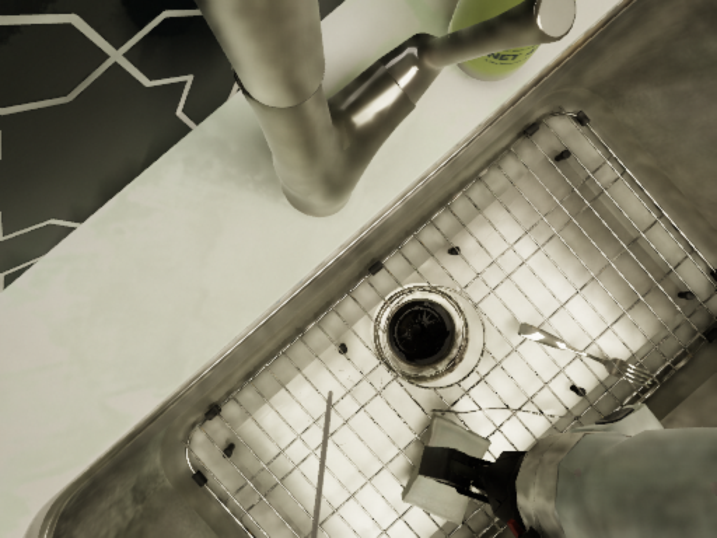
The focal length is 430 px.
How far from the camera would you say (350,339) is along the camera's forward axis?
0.556m

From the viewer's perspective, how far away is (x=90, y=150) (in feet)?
0.807

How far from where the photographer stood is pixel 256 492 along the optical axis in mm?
522

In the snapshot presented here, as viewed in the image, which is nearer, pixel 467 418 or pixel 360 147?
pixel 360 147

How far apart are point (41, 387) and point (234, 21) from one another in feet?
1.057

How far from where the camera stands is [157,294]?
307 mm

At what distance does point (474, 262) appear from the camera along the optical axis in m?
0.561

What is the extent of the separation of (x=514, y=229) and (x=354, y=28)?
348 millimetres

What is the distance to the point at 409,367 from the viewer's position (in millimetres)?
562

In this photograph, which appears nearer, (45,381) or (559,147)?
(45,381)

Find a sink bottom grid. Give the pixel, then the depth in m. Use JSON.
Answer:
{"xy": [577, 390], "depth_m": 0.537}

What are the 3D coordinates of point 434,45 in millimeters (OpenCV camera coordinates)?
(39, -113, 217)

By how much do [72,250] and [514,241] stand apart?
0.484 meters

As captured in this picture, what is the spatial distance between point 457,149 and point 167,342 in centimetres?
26.1

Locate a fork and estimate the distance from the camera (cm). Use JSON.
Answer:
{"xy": [534, 335], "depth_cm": 52.9}

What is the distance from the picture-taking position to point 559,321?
561 mm

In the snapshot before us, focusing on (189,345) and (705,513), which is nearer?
(705,513)

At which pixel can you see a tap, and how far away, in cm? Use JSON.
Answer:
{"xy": [345, 139], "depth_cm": 23.6}

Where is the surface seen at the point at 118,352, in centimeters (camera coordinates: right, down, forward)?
(-17.2, 6.0, 30.6)

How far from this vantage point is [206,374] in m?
0.329
